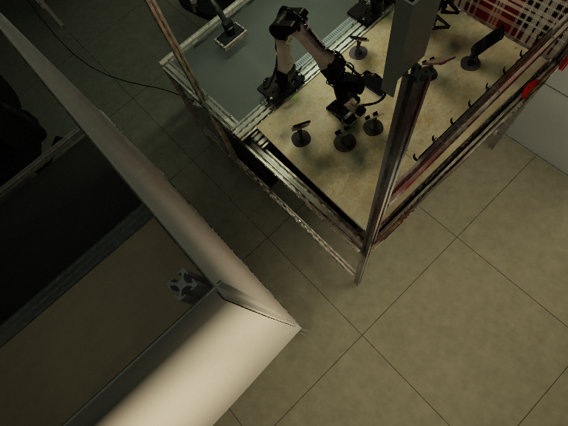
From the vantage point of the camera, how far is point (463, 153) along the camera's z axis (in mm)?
1491

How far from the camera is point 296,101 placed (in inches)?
65.79

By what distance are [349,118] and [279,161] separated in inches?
14.05

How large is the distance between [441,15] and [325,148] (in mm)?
886

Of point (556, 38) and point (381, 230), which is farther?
point (381, 230)

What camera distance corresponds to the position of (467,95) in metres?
1.561

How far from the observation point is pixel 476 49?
1536mm

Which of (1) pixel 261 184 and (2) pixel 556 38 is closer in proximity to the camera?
(2) pixel 556 38

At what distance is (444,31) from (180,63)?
3.991ft

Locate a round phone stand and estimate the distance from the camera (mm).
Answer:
(300, 137), 1561 mm

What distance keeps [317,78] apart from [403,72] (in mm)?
1261

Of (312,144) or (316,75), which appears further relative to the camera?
(316,75)

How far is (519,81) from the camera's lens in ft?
5.083

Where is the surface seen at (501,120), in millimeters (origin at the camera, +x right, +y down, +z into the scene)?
(911, -385, 1516)

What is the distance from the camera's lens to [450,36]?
5.503 feet

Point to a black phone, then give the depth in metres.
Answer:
(478, 46), 1.534 metres

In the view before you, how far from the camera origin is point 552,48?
5.205ft

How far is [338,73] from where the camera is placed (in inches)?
53.99

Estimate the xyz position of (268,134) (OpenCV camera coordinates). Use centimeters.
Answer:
(-7.2, -35.5, 163.2)
